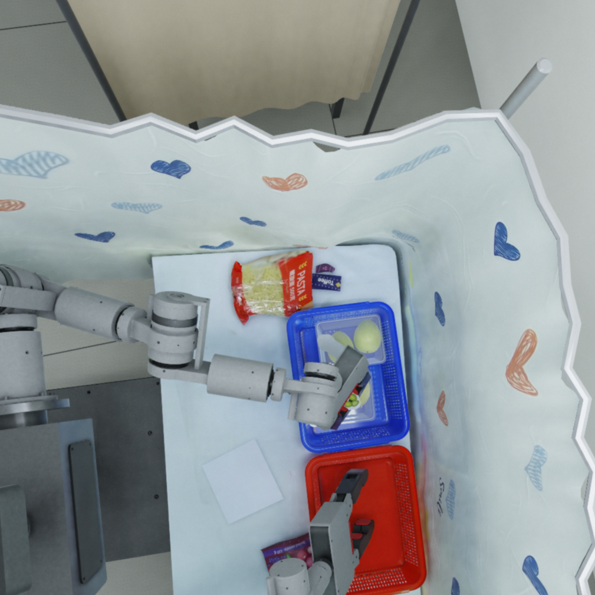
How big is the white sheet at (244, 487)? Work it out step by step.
Real size ≈ 16.4 cm
Edges: (228, 452), (255, 511)
Apparent size = √((255 − 228)² + (511 − 452)²) = 65 px
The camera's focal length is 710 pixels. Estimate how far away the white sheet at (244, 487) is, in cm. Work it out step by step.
Depth = focal length × real size / apparent size = 710 × 16.4 / 65 = 179.1 cm
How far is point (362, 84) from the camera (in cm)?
221.6
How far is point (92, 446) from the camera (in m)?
1.38
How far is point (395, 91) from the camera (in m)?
2.77
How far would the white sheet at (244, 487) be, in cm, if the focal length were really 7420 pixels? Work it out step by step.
Depth = focal length × real size / apparent size = 7420 × 16.4 / 65 = 1872.1 cm
